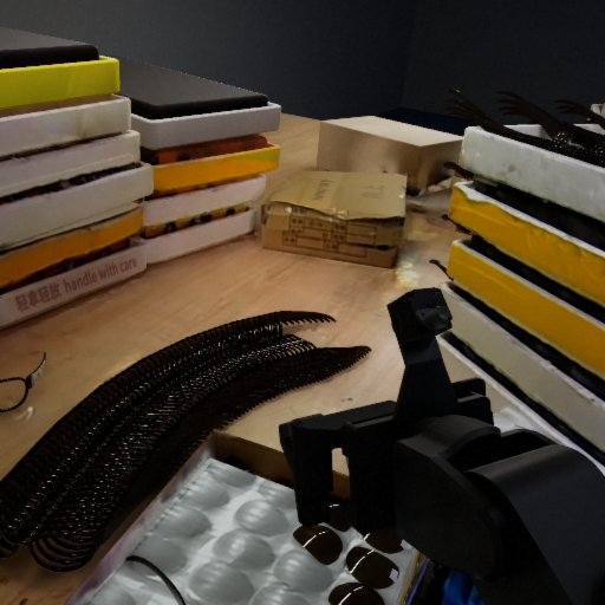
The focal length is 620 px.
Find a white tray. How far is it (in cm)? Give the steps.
Pixel: (508, 157)
Edge pixels: (528, 192), (544, 150)
Size in the image = √((544 − 528)² + (192 − 150)²) = 45 px
Actual size ≈ 5.5 cm
Distance = focal length × actual size / size in the image = 620 × 5.5 / 45 = 75.8 cm
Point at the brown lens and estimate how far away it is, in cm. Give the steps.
Pixel: (376, 573)
Edge pixels: (346, 556), (395, 580)
Size in the image = √((395 − 346)² + (580 − 556)²) = 55 px
Actual size ≈ 5.8 cm
Distance = focal length × actual size / size in the image = 620 × 5.8 / 55 = 65.4 cm
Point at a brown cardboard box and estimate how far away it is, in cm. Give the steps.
Pixel: (300, 207)
Edge pixels: (261, 214), (403, 221)
Size in the image = √((403 − 261)² + (221 − 214)²) = 142 px
Actual size ≈ 33.1 cm
Distance = focal length × actual size / size in the image = 620 × 33.1 / 142 = 144.5 cm
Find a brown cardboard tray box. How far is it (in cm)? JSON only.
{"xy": [234, 446], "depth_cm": 80.0}
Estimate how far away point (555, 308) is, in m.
0.800
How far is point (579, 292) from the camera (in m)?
0.787
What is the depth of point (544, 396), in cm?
83.5
